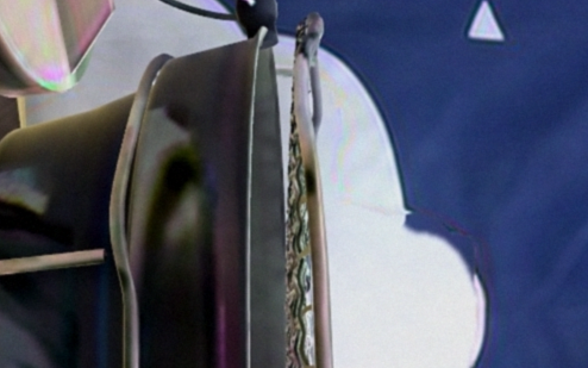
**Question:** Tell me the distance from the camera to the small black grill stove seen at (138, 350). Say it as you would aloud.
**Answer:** Two hundred seventy millimetres.

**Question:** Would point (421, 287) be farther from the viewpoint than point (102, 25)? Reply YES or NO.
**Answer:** YES.

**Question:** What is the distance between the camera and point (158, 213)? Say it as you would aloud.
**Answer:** Two hundred eighty-one millimetres.

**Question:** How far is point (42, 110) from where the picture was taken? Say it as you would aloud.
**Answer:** Five hundred sixty-seven millimetres.

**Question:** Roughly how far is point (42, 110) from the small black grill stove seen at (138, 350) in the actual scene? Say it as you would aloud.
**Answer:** Three hundred twenty-nine millimetres.

